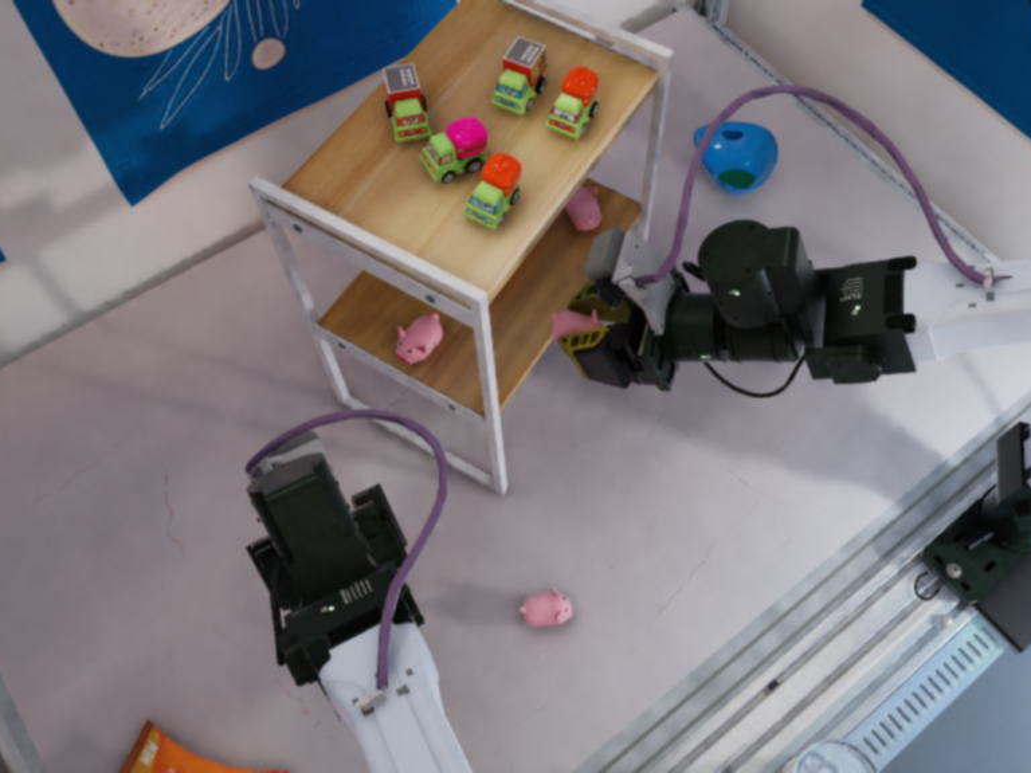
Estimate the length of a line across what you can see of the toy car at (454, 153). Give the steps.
True span ~ 5.6 cm
Edges: (428, 171), (487, 132)
Apparent span = sqrt((487 - 428)**2 + (171 - 132)**2) = 71 px
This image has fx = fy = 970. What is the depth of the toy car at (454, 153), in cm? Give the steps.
Distance = focal length * true span / apparent span = 970 * 5.6 / 71 = 76.5 cm
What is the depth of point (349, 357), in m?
1.088
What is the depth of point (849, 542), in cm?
100.9
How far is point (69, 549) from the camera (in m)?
0.973
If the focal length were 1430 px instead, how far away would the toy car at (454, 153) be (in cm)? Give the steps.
Distance = focal length * true span / apparent span = 1430 * 5.6 / 71 = 112.8 cm
